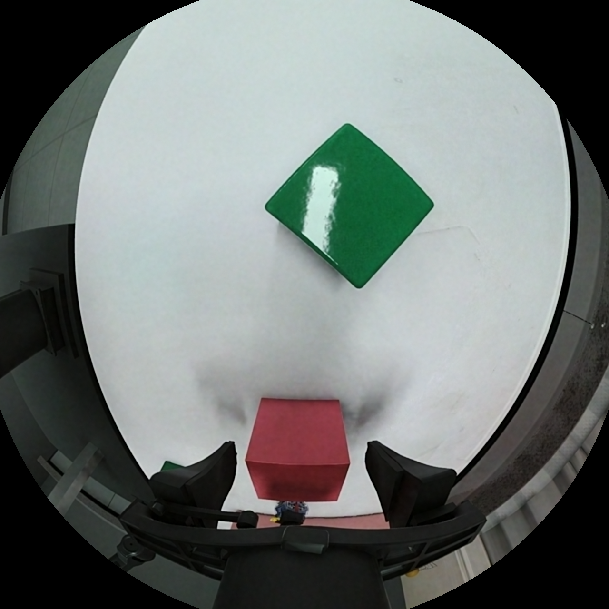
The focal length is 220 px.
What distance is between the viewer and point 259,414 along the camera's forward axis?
138 mm

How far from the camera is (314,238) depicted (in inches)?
3.00

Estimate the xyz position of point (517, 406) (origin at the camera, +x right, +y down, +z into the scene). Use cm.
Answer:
(28.7, 13.7, 17.6)

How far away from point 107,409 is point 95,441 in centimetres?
16.7

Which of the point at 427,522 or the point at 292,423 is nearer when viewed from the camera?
the point at 427,522

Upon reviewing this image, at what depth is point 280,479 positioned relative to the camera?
0.11 meters

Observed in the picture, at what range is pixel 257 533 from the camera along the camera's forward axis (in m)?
0.04

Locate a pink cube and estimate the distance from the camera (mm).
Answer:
(308,448), 112 mm

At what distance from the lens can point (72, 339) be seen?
15.0 cm

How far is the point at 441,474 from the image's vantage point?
0.06 m

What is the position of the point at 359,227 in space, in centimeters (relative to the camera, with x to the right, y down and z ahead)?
(2.0, -2.8, 7.5)

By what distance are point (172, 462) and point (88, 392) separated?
0.15 metres

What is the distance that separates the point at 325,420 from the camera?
0.14m

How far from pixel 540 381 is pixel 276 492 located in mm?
304

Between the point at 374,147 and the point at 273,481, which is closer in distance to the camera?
the point at 374,147

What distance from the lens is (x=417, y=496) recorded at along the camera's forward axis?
59 millimetres

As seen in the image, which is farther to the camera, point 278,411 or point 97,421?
point 97,421
